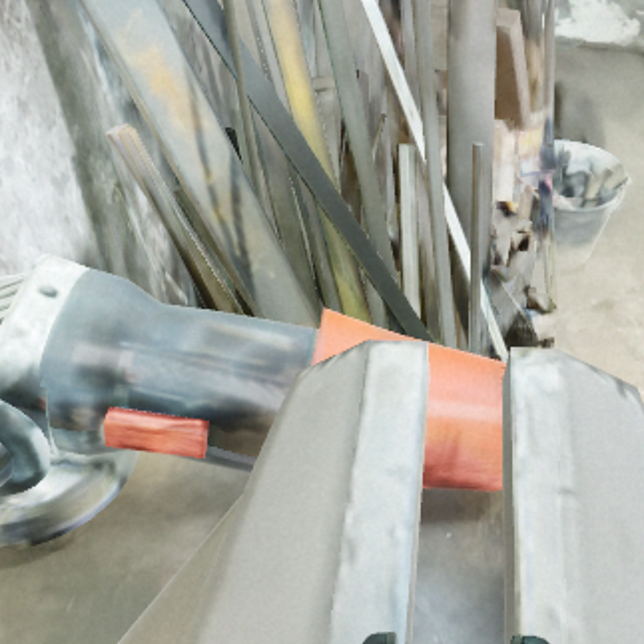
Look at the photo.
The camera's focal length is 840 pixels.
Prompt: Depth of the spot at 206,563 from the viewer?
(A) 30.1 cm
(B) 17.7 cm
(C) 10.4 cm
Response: B

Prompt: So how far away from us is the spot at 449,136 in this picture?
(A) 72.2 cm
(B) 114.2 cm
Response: B

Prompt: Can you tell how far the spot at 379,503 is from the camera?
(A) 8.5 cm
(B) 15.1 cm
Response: B

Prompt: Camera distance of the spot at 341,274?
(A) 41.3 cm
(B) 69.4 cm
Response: B

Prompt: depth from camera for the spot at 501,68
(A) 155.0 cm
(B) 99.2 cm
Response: A

